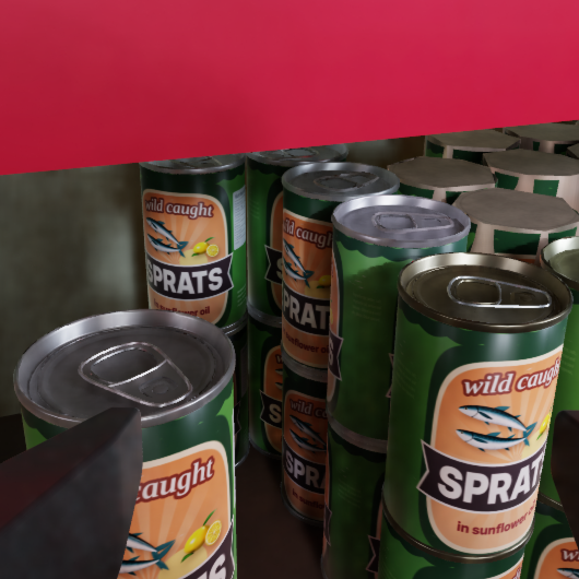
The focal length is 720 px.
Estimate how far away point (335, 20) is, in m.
0.114
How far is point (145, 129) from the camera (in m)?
0.109
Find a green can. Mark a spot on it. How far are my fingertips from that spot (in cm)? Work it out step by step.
Where the fingertips would meet: at (347, 445), depth ≈ 10.6 cm
Green can: at (498, 359), depth ≈ 20.7 cm
Ahead = object depth - fingertip depth = 20.7 - 10.6 = 10.1 cm
Right of the fingertips ≈ 5.0 cm
Down from the fingertips ≈ 0.5 cm
Straight-line distance = √(ahead² + right² + down²) = √(10.1² + 5.0² + 0.5²) = 11.3 cm
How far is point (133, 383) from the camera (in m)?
0.174
